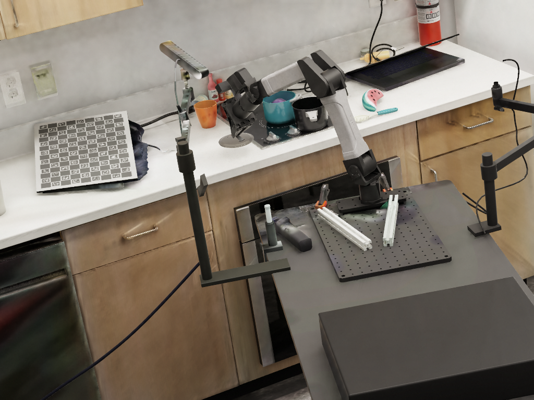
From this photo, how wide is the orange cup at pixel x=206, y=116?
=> About 0.2 feet
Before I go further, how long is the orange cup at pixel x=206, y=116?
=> About 0.3 feet
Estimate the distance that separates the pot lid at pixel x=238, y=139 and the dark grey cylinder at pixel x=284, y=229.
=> About 1.6 feet
